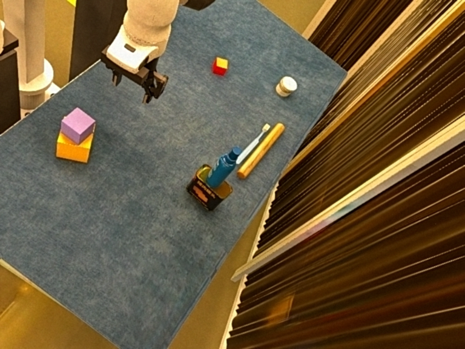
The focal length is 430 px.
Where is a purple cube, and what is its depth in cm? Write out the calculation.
Pixel: (74, 126)
Endpoints: (65, 117), (89, 135)
Size in the image = √((89 - 65)² + (135 - 117)²) = 30 px
True size ≈ 6.9 cm
Depth = focal length · true size / size in the image = 430 · 6.9 / 30 = 98.9 cm
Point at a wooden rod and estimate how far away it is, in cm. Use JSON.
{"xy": [261, 150], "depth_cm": 121.4}
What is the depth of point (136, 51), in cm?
79.7
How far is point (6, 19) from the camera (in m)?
1.26
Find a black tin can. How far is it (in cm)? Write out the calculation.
Pixel: (209, 197)
Endpoints: (194, 175), (222, 201)
Size in the image = √((222 - 194)² + (201 - 175)²) = 38 px
True size ≈ 9.4 cm
Depth = focal length · true size / size in the image = 430 · 9.4 / 38 = 106.4 cm
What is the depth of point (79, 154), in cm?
99.6
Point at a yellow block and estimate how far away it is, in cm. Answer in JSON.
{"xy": [80, 151], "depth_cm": 98.6}
